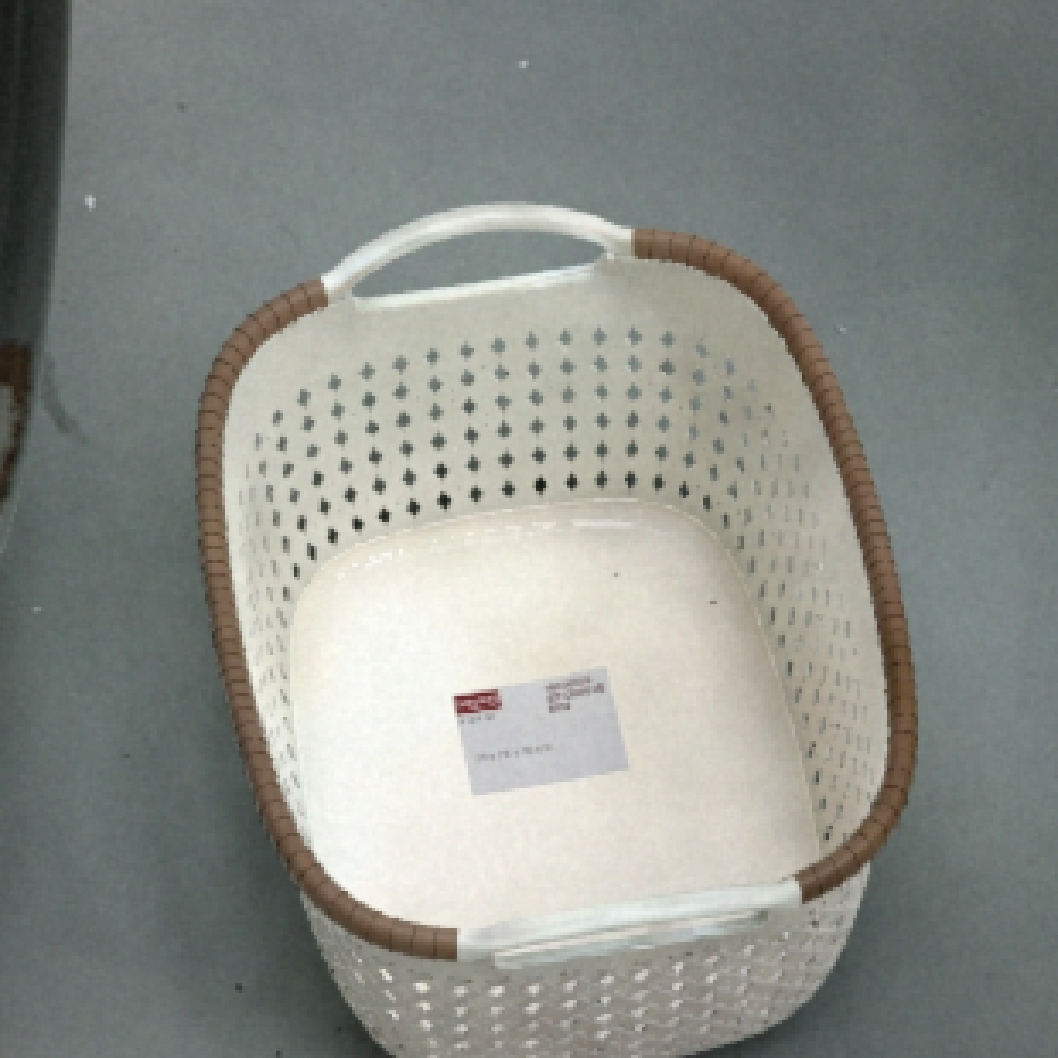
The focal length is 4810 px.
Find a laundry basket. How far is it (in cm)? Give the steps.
Position in the image: (656, 817)
Endpoints: (229, 707), (894, 560)
Size in pixels = sqrt((894 - 229)^2 + (707 - 560)^2) = 681 px
Real size: about 23.8 cm
Depth = focal length * real size / size in pixels = 4810 * 23.8 / 681 = 168.1 cm
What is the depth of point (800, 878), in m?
1.612
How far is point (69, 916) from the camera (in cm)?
179.2
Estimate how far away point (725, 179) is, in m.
1.970
